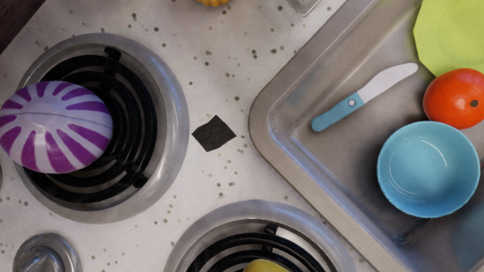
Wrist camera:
Say how far the blue handled knife seen at (376, 88) is from the blue bowl seen at (425, 166). Round it. Spell it out.
Eight centimetres
What width must the gripper clear to close on the blue bowl seen at (425, 166)? Round it. Spell it out.
Eight centimetres
